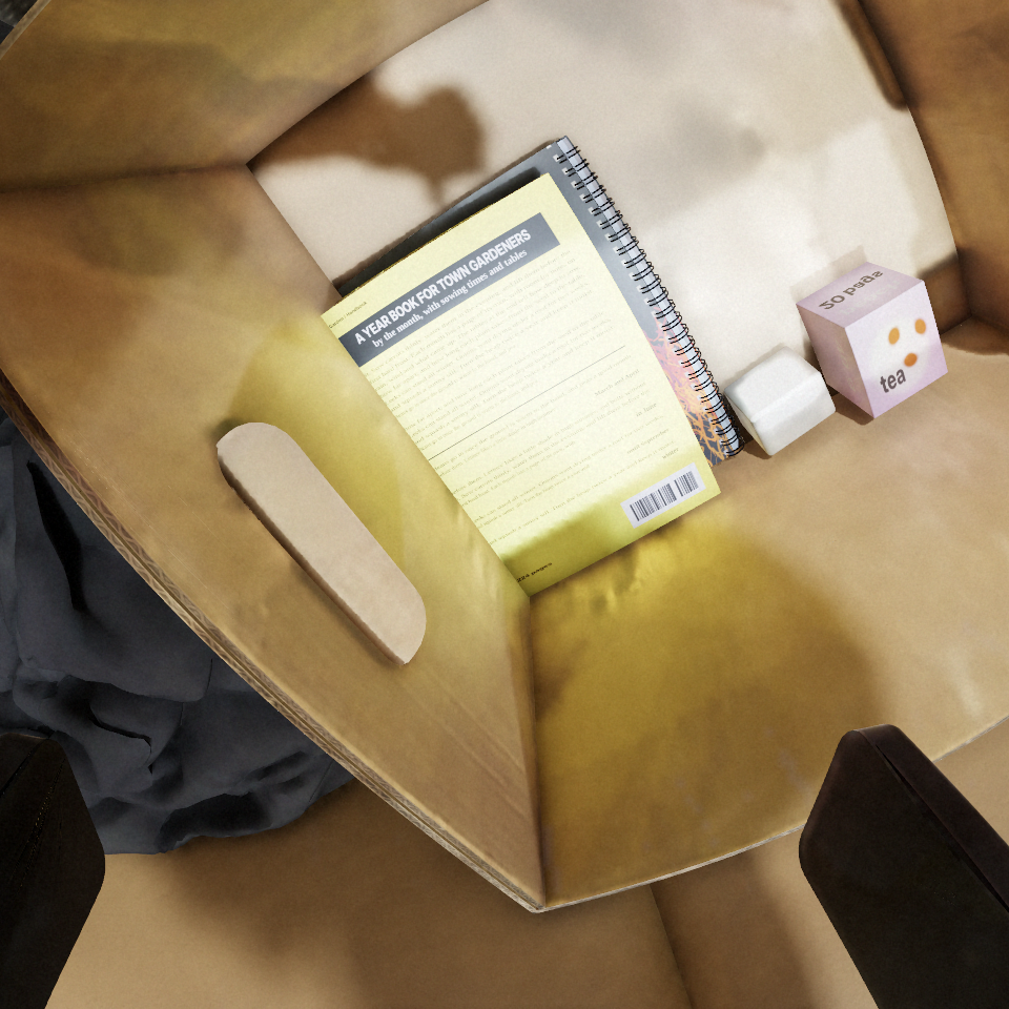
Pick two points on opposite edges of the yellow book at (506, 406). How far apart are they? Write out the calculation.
True size ≈ 13.7 cm
Opposite edges: (424, 456), (639, 327)
Apparent size = √((639 − 424)² + (456 − 327)²) = 251 px
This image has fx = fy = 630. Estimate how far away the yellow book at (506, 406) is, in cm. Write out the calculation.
Depth = focal length × true size ÷ apparent size = 630 × 13.7 ÷ 251 = 34.4 cm
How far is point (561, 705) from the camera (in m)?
0.299
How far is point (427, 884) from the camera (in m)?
0.250
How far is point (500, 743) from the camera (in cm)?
25.3
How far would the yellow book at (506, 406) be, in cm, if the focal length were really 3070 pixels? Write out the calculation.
Depth = focal length × true size ÷ apparent size = 3070 × 13.7 ÷ 251 = 167.6 cm
